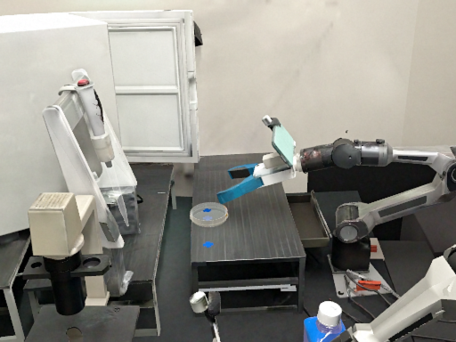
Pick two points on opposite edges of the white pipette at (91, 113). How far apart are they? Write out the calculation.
True span: about 14.8 cm
Edges: (73, 83), (113, 148)
Span in the image = sqrt((113 - 73)^2 + (148 - 83)^2) = 76 px
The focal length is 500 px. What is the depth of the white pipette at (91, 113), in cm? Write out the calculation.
Depth = focal length * true span / span in the image = 500 * 14.8 / 76 = 97.4 cm
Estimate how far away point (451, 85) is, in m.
1.559
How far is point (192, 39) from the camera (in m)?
1.351
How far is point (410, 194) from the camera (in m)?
1.192
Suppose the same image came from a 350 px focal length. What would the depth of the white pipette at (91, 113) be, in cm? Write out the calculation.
Depth = focal length * true span / span in the image = 350 * 14.8 / 76 = 68.2 cm
